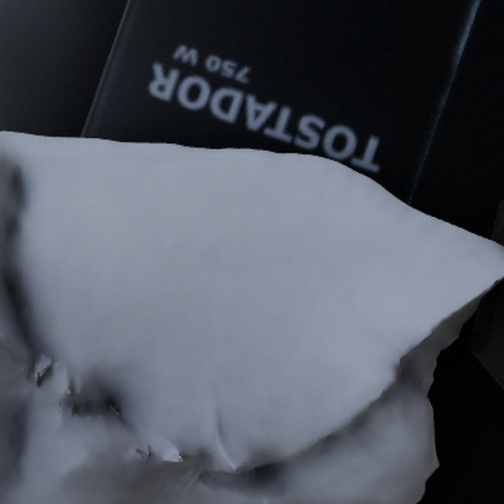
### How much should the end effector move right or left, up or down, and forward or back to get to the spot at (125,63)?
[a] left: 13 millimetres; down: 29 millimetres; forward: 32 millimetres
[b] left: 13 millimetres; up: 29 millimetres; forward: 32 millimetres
b

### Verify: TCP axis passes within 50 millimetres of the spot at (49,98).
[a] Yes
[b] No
a

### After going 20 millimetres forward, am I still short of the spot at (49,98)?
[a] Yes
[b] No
a

